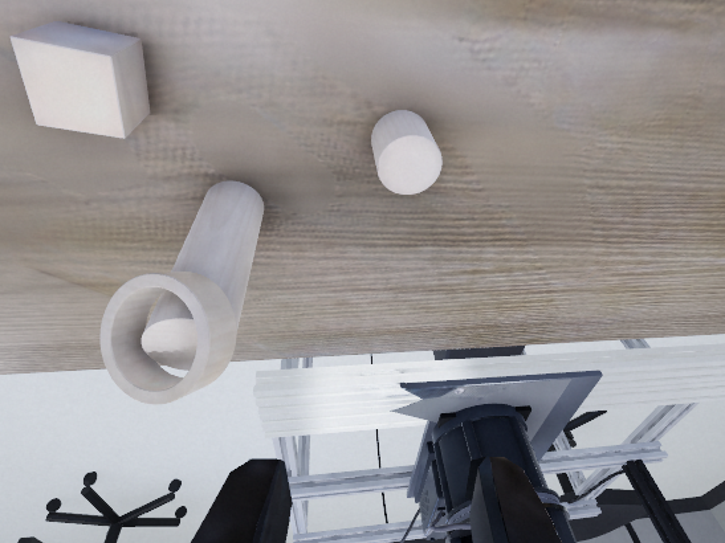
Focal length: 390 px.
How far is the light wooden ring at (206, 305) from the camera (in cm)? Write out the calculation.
Actual size ≈ 4.3 cm
Edges: (104, 362), (230, 304)
Size in the image = √((230 - 104)² + (362 - 304)²) = 139 px
Distance = focal length · actual size / size in the image = 390 · 4.3 / 139 = 12.1 cm
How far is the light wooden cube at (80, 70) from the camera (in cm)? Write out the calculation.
Actual size ≈ 3.9 cm
Edges: (71, 129), (87, 27)
Size in the image = √((87 - 71)² + (129 - 27)²) = 103 px
Distance = focal length · actual size / size in the image = 390 · 3.9 / 103 = 14.8 cm
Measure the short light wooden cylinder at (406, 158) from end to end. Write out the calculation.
Actual size ≈ 4.0 cm
Edges: (385, 115), (422, 190)
Size in the image = √((422 - 385)² + (190 - 115)²) = 84 px
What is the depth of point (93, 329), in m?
0.249
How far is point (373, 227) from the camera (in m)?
0.225
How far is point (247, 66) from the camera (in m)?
0.165
